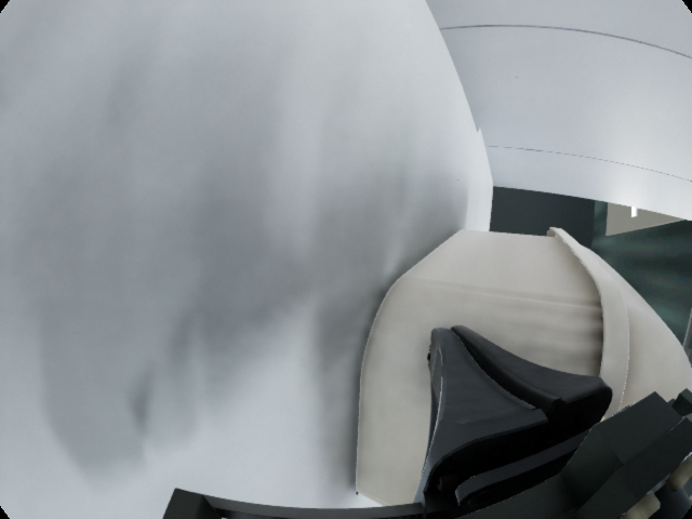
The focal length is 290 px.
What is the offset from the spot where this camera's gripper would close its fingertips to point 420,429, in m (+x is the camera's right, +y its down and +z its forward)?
(-0.002, 0.058, 0.021)

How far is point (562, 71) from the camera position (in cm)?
24.9

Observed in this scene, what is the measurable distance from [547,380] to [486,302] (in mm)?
85

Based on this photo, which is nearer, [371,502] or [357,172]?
[357,172]

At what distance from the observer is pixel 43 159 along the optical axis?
31 millimetres

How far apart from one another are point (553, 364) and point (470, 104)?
45.9 centimetres

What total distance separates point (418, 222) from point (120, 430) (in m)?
0.213

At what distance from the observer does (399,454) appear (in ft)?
0.504

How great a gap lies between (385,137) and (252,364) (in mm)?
128

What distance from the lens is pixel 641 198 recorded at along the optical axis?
0.553 meters

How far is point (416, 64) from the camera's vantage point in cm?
17.6

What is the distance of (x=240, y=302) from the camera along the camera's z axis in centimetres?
8.3

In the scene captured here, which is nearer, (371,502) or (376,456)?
(376,456)

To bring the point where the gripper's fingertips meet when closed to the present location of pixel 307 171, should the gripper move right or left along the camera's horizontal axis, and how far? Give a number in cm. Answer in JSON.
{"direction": "left", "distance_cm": 5.7}

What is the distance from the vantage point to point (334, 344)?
0.135 m

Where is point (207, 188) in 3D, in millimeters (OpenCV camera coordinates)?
(-35, -18, 68)

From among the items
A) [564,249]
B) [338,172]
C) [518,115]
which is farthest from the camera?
[518,115]

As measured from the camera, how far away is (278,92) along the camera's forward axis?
0.081 m

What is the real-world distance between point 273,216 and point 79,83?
0.068 meters

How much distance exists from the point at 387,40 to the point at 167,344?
0.178 m

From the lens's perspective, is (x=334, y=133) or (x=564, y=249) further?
(x=564, y=249)

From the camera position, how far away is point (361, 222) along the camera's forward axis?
139 millimetres

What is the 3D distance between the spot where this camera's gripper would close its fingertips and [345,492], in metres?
0.176

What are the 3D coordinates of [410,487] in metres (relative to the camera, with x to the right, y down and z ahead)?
(0.044, 0.156, 0.155)

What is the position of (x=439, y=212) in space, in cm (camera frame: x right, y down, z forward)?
(8.9, -4.5, 26.7)

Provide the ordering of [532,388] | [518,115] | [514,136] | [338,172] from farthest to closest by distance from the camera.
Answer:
1. [514,136]
2. [518,115]
3. [338,172]
4. [532,388]

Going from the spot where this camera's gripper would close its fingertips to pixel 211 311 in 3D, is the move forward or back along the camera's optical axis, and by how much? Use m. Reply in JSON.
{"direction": "back", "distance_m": 0.045}
